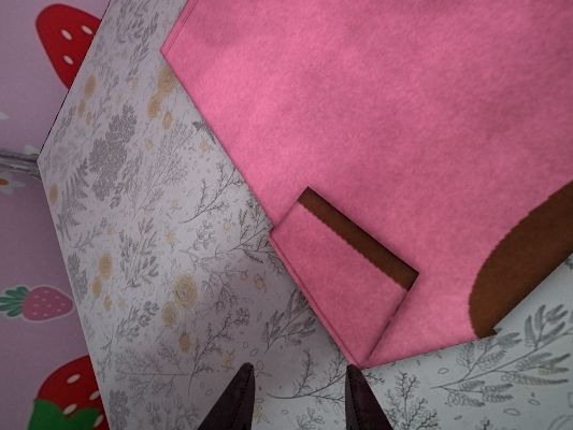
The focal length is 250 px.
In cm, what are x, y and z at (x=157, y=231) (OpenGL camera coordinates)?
(-15.8, -2.1, -33.3)

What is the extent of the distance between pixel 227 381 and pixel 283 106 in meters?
0.268

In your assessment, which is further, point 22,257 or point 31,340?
point 22,257

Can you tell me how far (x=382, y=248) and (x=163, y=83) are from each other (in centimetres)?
34.0

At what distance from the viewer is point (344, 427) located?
7.40 inches

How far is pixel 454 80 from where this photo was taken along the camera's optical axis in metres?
0.154

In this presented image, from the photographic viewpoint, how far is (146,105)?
36.1 cm

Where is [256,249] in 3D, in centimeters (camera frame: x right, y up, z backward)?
(-2.7, -3.3, -24.4)

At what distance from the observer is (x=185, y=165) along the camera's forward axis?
0.309 metres

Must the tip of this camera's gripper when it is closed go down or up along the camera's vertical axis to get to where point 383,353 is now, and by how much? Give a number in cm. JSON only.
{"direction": "down", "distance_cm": 3.9}

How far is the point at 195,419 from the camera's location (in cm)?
27.8

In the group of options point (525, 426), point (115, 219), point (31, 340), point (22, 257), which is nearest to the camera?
point (525, 426)

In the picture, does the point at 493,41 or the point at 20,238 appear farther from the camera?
the point at 20,238

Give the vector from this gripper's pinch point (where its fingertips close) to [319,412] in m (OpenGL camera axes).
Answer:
(0.022, -0.100, -0.113)

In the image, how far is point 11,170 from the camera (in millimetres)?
589

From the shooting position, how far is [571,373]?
4.76 inches

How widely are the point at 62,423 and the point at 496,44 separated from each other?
65.4 cm

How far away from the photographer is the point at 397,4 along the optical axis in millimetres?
177

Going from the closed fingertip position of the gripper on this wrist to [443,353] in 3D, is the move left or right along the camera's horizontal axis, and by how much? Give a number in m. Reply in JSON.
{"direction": "right", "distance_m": 0.096}

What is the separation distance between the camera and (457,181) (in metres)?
0.150

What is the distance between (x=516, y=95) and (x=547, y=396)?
170mm

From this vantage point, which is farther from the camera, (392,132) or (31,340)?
(31,340)

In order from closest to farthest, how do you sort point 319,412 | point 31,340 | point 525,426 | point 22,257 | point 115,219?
point 525,426 < point 319,412 < point 115,219 < point 31,340 < point 22,257

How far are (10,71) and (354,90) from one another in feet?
2.063

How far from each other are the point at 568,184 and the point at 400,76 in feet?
0.389

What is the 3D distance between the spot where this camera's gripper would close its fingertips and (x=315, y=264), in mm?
114

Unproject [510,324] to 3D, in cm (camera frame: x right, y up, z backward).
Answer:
(13.1, -6.4, -13.6)
